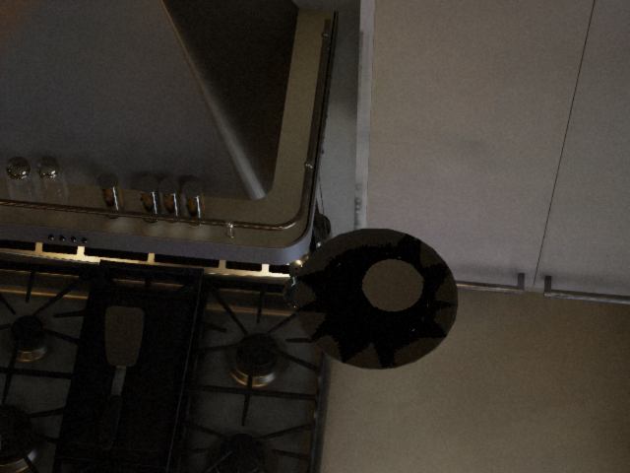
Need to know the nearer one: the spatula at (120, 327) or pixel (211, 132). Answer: Pixel (211, 132)
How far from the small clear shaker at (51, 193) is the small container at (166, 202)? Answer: Approximately 0.18 m
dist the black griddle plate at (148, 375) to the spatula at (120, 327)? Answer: Approximately 0.11 m
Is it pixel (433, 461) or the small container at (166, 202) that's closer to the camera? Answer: The small container at (166, 202)
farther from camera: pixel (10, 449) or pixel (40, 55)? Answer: Pixel (10, 449)
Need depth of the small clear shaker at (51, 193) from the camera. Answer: Approximately 2.44 m
